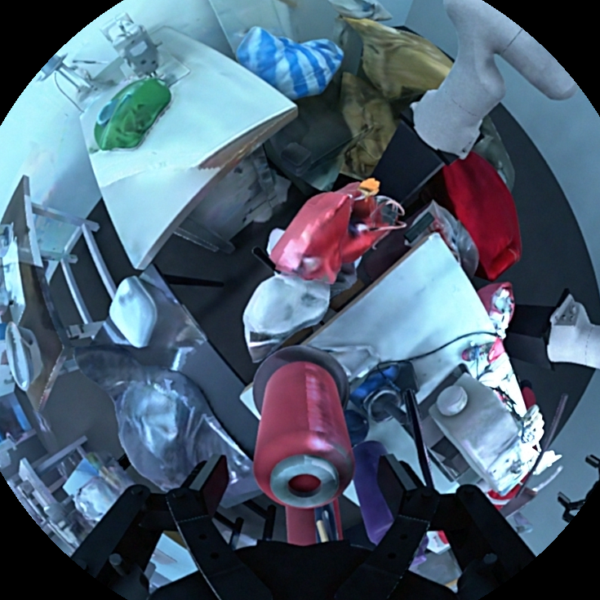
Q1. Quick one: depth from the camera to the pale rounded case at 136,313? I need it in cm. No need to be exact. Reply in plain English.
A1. About 54 cm from the camera.

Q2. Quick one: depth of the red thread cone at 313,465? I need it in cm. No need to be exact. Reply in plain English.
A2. About 10 cm from the camera.

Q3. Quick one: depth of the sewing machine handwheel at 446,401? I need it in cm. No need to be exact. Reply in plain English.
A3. About 36 cm from the camera.

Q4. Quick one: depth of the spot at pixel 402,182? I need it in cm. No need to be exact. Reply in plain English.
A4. About 61 cm from the camera.

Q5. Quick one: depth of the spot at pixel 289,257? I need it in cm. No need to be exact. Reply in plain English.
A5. About 23 cm from the camera.

